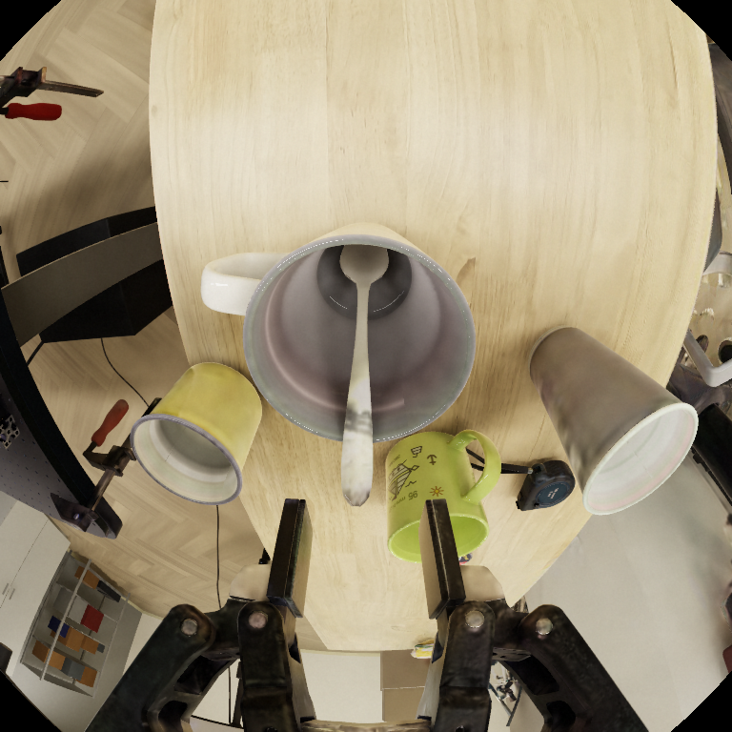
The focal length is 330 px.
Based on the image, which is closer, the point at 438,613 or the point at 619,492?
the point at 438,613

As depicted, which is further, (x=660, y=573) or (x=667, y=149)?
(x=660, y=573)

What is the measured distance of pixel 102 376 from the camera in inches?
43.04

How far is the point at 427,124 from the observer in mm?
171

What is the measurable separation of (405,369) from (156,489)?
187.5 centimetres

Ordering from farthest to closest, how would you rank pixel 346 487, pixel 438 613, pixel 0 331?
pixel 0 331 > pixel 346 487 > pixel 438 613

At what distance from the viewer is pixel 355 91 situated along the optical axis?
0.160 metres

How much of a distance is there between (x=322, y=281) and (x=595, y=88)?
26.3 centimetres

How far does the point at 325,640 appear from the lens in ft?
2.551

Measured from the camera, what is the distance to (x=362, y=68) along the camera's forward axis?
151mm

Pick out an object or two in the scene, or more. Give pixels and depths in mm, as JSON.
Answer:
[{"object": "green cup", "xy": [437, 471], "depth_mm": 254}, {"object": "teaspoon", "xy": [360, 266], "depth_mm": 189}, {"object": "gray cup", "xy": [613, 438], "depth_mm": 135}, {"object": "yellow cup", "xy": [203, 416], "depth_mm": 206}, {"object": "tape measure", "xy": [545, 489], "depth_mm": 301}]

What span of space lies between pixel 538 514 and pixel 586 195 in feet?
1.293

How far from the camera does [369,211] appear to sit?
0.203 metres

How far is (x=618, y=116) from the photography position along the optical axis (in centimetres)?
14.7

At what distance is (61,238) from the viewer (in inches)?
17.15

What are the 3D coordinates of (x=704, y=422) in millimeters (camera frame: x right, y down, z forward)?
(1338, 224, 784)

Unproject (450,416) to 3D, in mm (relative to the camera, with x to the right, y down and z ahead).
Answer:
(77, 46, 290)

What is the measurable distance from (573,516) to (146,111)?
4.612 feet
